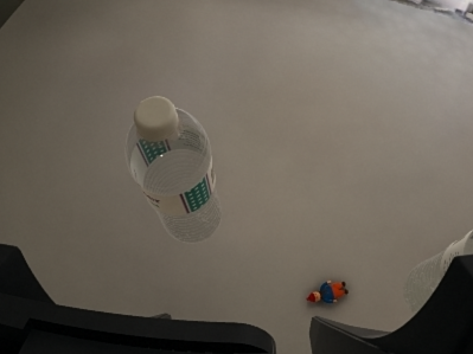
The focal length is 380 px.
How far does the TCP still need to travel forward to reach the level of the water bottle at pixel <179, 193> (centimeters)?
approx. 12.5 centimeters
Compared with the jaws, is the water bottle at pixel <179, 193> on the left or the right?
left
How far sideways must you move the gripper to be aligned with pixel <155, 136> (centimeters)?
left: 5.5 centimeters
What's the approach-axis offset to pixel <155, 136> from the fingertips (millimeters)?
approx. 108 millimeters
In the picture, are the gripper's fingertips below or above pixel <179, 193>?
below
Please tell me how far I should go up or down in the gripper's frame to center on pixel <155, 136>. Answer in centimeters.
up: 4.5 centimeters
